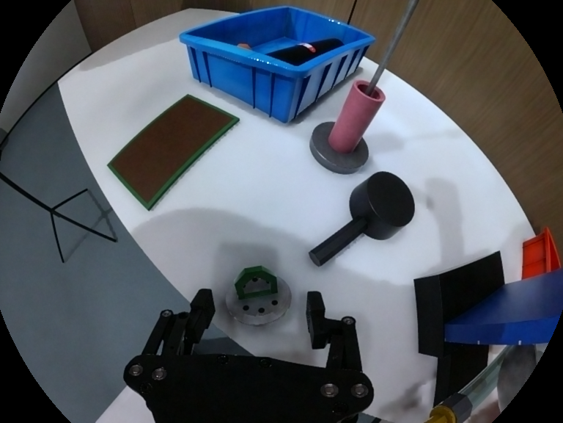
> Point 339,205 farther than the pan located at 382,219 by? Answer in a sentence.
Point 339,205 is 3.2 cm farther back.
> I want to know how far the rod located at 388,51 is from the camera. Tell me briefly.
9.4 cm, roughly.
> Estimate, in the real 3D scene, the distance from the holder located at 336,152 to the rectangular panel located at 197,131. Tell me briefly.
14.0 cm or so.
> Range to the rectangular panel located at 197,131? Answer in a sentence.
Its depth is about 18.6 cm.
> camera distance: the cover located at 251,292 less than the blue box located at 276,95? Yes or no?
Yes
